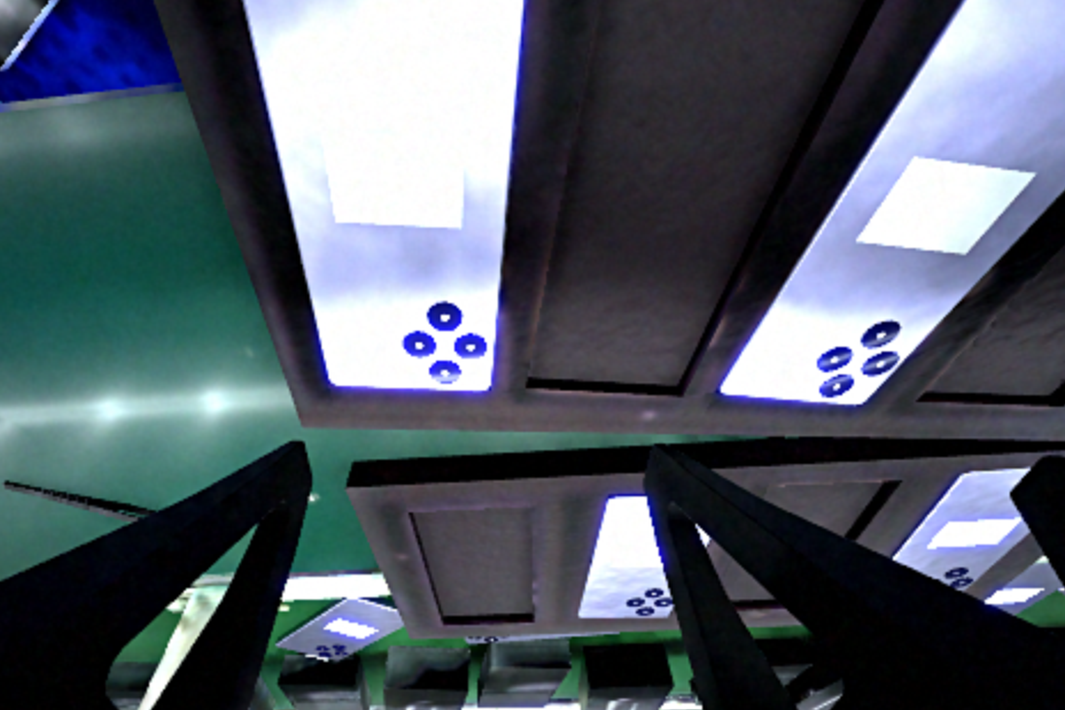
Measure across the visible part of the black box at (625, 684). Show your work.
Actual span ≈ 11.0 cm
Edges: (578, 684), (674, 684)
Span in the image = 674 − 578 = 96 px
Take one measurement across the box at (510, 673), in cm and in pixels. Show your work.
Actual span ≈ 9.6 cm
Edges: (480, 673), (566, 673)
Span in the image = 566 − 480 = 86 px
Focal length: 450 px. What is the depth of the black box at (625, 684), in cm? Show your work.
Depth = focal length × actual span ÷ span in the image = 450 × 11.0 ÷ 96 = 51.6 cm
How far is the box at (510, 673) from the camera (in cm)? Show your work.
Depth = focal length × actual span ÷ span in the image = 450 × 9.6 ÷ 86 = 50.2 cm
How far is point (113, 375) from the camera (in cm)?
23.4
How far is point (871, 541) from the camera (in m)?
0.302
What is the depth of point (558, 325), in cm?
19.9
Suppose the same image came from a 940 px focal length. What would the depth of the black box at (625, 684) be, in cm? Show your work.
Depth = focal length × actual span ÷ span in the image = 940 × 11.0 ÷ 96 = 107.7 cm
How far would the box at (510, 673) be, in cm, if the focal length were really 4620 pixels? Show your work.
Depth = focal length × actual span ÷ span in the image = 4620 × 9.6 ÷ 86 = 515.7 cm
